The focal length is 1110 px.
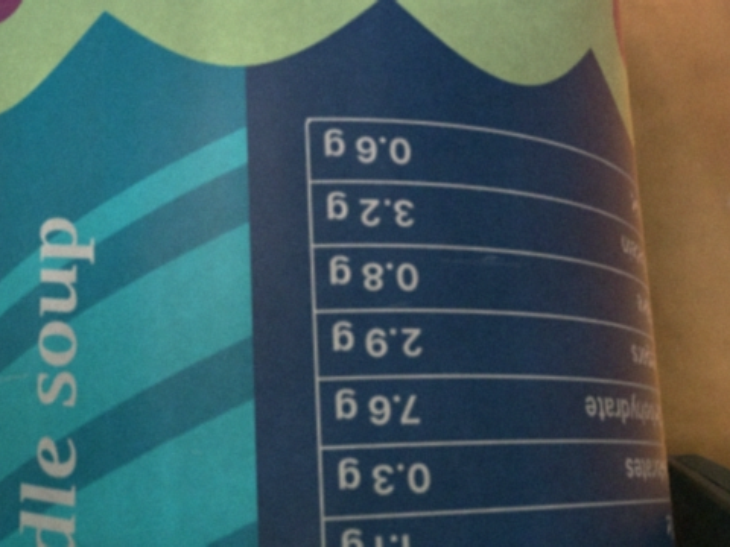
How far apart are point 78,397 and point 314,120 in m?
0.03

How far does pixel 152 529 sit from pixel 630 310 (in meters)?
0.05

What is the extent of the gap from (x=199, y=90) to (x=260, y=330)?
0.073 feet

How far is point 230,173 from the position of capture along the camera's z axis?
9.7cm

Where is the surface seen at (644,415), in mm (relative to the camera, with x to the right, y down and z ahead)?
(28, 14, 112)

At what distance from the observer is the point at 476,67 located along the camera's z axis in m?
0.10

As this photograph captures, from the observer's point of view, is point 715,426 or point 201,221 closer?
point 201,221

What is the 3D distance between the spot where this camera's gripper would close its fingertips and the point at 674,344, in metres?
0.06

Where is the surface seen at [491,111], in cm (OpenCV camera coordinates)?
(1.2, -1.5, 10.4)

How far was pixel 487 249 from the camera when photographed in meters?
0.10

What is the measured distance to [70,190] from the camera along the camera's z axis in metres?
0.10

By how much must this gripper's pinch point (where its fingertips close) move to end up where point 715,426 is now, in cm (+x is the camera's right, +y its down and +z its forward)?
(5.5, -0.1, 1.3)

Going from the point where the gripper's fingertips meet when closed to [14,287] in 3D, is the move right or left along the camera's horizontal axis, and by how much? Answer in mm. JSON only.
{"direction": "left", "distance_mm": 26}

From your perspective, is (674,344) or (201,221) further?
(674,344)

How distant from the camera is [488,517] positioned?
0.09 meters

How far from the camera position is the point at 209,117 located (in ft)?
0.32

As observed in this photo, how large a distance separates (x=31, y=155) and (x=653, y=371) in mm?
67

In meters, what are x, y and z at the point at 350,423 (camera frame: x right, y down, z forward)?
(-0.001, 0.012, 0.093)

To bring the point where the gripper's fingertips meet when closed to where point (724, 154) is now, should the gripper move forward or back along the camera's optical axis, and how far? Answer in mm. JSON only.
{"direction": "forward", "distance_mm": 19}

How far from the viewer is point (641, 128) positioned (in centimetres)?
16.5

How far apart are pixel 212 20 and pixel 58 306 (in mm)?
29

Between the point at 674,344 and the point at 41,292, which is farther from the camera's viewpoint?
the point at 674,344

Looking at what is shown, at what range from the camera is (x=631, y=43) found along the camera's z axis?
0.552ft

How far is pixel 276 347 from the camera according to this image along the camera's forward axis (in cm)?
9.3
